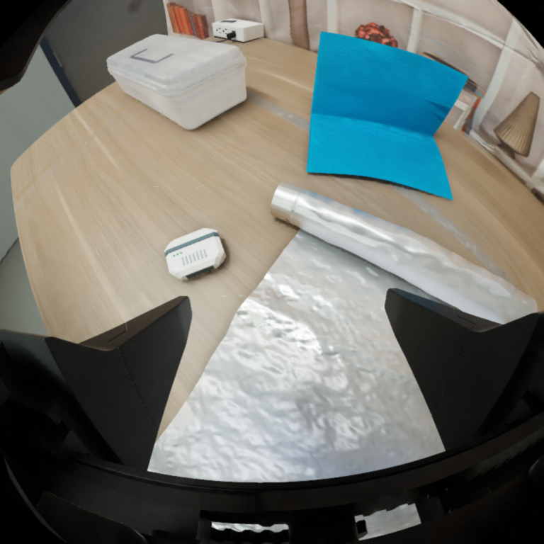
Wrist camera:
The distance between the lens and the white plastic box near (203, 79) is 29 centimeters.
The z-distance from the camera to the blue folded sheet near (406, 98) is 30 centimeters.
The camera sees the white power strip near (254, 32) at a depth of 49 centimeters.
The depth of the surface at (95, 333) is 25 centimeters.
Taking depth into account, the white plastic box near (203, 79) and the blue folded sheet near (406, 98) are 30 centimeters apart.
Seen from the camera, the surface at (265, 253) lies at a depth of 28 centimeters.
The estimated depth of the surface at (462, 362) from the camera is 6 centimeters.
